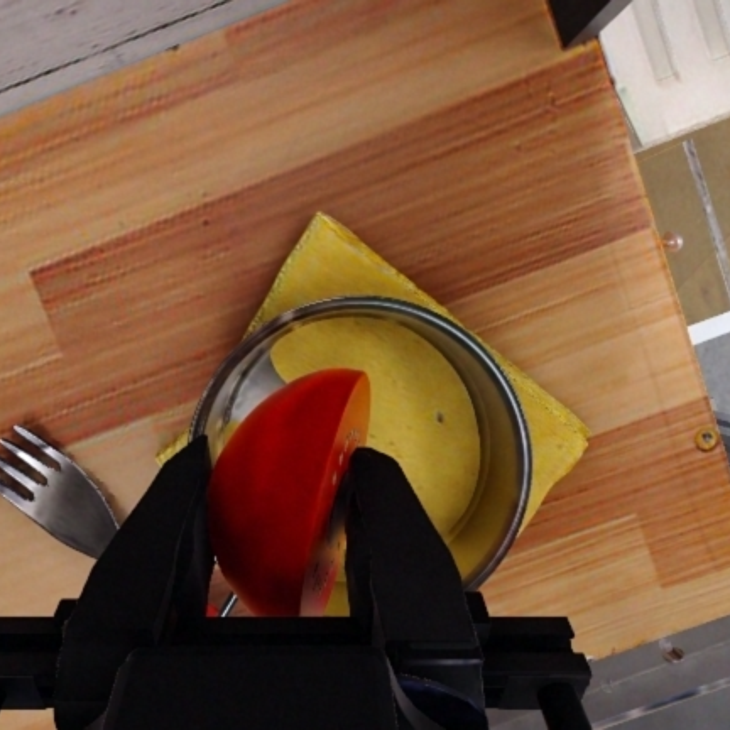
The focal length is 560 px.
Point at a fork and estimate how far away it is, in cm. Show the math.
Location: (85, 509)
Opposite edges: (31, 518), (75, 461)
Span in the image = sqrt((75 - 31)^2 + (518 - 461)^2) = 72 px
Actual span: about 2.6 cm
Depth = focal length * actual span / span in the image = 560 * 2.6 / 72 = 20.2 cm
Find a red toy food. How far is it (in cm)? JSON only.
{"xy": [283, 457], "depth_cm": 10.5}
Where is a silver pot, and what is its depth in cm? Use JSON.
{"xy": [227, 401], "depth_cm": 18.6}
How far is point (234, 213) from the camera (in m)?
0.188
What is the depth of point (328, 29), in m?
0.182
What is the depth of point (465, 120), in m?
0.184
